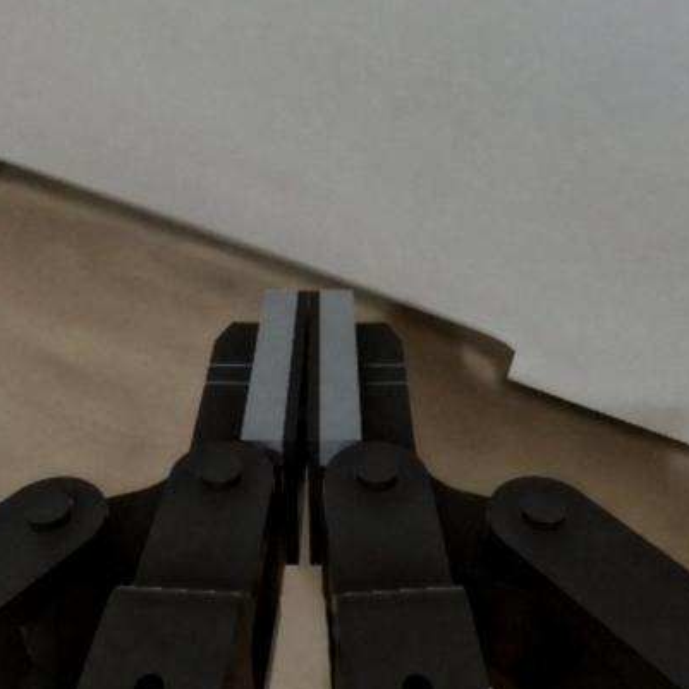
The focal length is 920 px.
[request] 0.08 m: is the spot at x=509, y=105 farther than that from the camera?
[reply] yes
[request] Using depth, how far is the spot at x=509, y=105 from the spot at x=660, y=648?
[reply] About 0.091 m apart.
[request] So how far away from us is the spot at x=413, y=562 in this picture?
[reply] 0.095 m, roughly.
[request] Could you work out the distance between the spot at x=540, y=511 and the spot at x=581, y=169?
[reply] Somewhere around 0.078 m.
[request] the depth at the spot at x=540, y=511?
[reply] Somewhere near 0.099 m.
